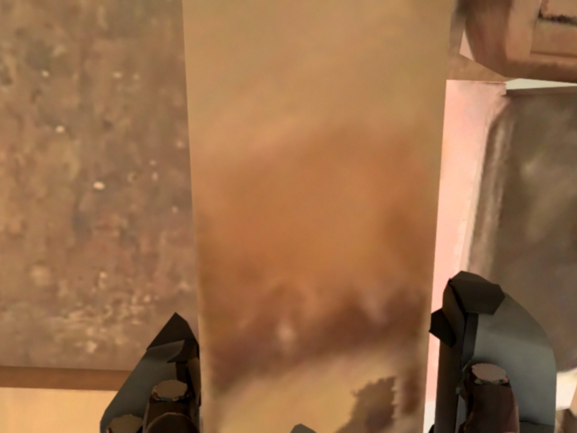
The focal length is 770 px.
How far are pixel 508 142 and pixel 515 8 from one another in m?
0.072

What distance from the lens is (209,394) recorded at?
177 mm

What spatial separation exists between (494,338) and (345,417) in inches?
1.73

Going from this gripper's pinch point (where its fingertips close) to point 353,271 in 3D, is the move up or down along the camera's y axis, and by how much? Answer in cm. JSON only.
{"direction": "up", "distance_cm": 2.3}

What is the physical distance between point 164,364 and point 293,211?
5.2 cm

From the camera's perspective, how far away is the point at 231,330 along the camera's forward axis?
171 millimetres

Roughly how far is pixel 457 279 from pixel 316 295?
3.8 cm

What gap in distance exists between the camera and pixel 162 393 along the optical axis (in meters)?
0.159

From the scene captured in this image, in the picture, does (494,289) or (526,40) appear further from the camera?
(526,40)

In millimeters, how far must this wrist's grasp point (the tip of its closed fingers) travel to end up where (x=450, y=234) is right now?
221

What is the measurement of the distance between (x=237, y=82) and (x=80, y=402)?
27.8cm

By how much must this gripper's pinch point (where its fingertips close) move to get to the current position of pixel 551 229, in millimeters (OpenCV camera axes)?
(137, -28, 202)

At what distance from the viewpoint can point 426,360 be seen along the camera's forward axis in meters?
0.186

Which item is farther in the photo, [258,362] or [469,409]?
[258,362]

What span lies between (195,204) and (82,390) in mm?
253

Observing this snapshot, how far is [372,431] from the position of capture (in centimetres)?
19.2

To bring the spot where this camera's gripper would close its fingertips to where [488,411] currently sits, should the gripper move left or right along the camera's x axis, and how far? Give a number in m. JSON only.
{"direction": "right", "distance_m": 0.031}

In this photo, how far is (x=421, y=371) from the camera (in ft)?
0.613

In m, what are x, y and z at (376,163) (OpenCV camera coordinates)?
(0.018, -0.011, 0.161)

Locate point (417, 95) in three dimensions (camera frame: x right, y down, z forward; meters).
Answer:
(0.026, -0.025, 0.156)

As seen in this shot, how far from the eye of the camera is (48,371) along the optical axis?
38.9 cm

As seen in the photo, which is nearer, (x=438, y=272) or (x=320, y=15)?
(x=320, y=15)

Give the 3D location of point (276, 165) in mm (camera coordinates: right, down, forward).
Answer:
(-2, -10, 156)

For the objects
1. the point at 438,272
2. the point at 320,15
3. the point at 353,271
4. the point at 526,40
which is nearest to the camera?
the point at 320,15

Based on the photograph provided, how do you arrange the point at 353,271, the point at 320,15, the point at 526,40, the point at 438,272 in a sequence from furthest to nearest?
the point at 438,272
the point at 526,40
the point at 353,271
the point at 320,15

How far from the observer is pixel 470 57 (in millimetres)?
402

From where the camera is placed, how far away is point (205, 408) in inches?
7.01
